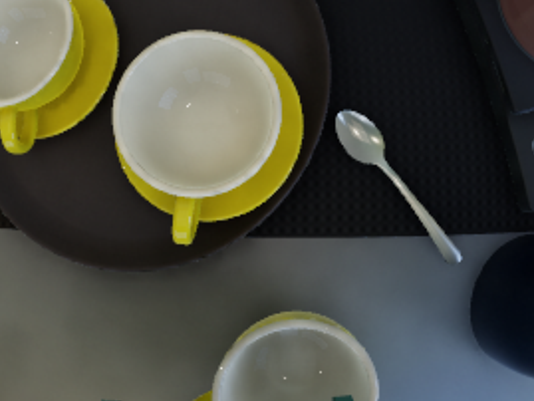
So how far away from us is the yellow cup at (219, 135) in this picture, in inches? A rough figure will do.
roughly 12in
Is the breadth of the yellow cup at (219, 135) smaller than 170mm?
yes
